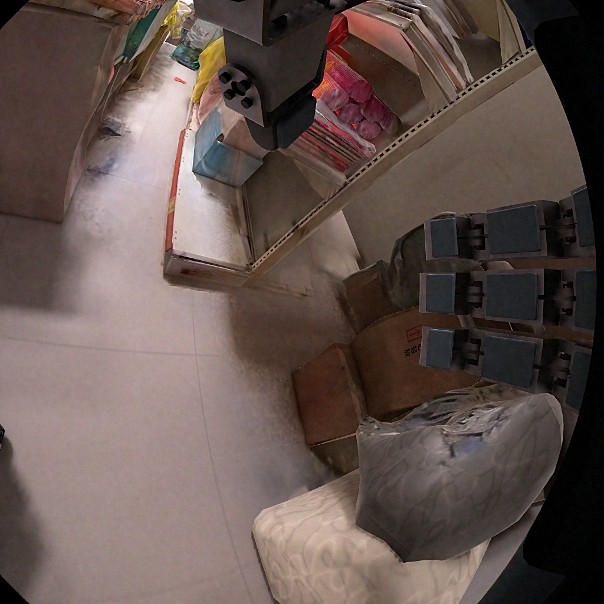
### Ranking the surface at [432, 286] and the brown carton at [326, 384] by distance from the camera, which comes out farther?
Between the surface at [432, 286] and the brown carton at [326, 384], the one lying at greater depth is the brown carton at [326, 384].

### camera to the surface at [360, 348] distance pls
(in centimeters)
The estimated depth of the surface at [360, 348] from the camera is 104.2 cm.

### From where this photo was taken, how far away is the surface at [102, 121], in centimeters?
The surface at [102, 121] is at a depth of 101.3 cm.

### camera to the blue-grey box at [217, 154] distance pls
(in centimeters)
Relative to the camera, the blue-grey box at [217, 154] sits at a depth of 109.3 cm.

